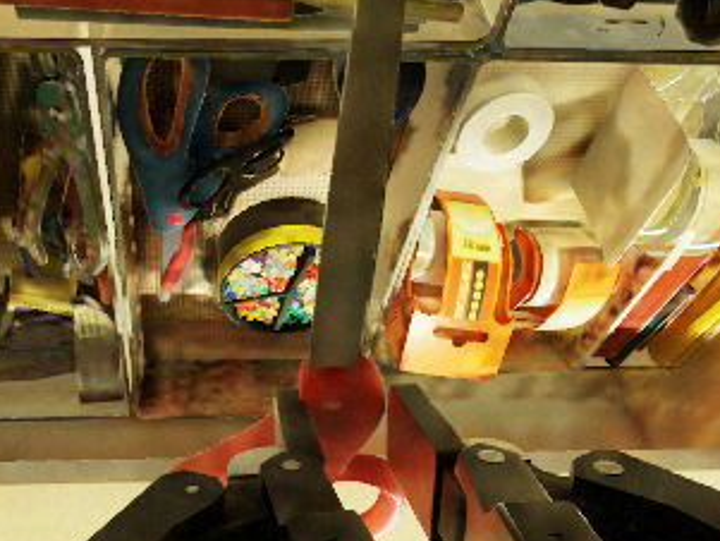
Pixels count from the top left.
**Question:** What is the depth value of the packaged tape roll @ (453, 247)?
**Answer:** 389 mm.

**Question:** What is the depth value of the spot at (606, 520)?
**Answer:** 120 mm.

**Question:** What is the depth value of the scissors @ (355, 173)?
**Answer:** 107 mm.

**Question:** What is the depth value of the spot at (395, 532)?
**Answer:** 294 mm.

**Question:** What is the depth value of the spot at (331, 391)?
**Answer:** 150 mm.

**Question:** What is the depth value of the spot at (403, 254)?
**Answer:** 383 mm.

